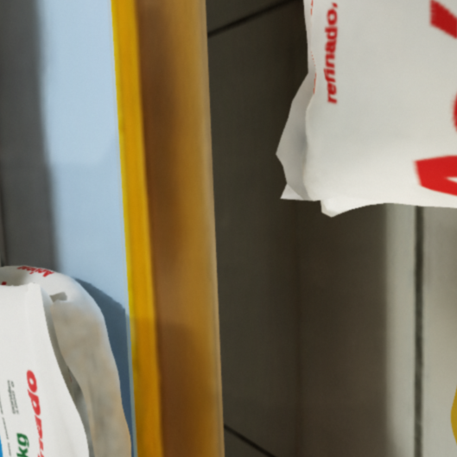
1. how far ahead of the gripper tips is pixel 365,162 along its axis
roughly 8.4 cm
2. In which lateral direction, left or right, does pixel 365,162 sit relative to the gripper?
right
